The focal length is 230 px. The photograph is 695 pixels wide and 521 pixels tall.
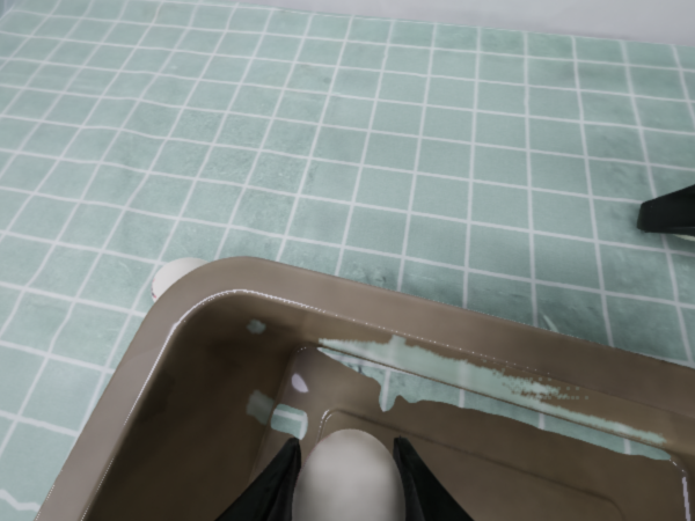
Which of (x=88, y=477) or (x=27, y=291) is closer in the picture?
(x=88, y=477)

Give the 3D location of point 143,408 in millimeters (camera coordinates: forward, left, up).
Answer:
(79, 65, -48)

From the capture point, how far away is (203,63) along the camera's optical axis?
264mm

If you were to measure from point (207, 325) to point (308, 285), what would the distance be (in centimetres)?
4.5

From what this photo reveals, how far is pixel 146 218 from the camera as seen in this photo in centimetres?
20.8

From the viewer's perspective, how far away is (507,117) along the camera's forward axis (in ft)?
0.698

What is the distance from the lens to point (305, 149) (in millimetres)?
218

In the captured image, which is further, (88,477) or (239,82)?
(239,82)

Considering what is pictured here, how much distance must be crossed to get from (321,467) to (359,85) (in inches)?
11.63

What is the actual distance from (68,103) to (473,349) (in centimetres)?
42.6

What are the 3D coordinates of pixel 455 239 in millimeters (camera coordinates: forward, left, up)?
(181, -87, 17)

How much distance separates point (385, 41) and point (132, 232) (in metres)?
0.313

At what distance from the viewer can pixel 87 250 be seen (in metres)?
0.199

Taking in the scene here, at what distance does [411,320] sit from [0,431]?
281 millimetres

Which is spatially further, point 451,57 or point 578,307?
point 451,57

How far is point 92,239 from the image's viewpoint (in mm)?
203

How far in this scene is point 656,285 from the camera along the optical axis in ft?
0.519

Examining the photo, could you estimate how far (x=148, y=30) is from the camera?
0.944 ft

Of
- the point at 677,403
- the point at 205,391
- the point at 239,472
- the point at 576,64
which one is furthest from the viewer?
the point at 576,64

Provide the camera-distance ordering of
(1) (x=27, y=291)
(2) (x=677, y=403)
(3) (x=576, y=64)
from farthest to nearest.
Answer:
(3) (x=576, y=64), (1) (x=27, y=291), (2) (x=677, y=403)

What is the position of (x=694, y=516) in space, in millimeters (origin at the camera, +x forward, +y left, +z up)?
(119, -189, -139)

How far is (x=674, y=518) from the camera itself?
121mm

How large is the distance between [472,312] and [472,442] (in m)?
0.117
